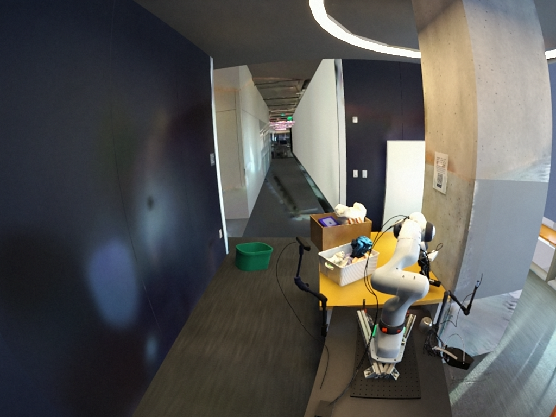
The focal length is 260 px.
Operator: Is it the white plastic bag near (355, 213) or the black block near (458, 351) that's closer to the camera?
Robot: The black block.
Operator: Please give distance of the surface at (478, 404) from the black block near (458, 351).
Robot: 95.5 centimetres.
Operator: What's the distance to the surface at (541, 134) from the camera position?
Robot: 101.8 centimetres.
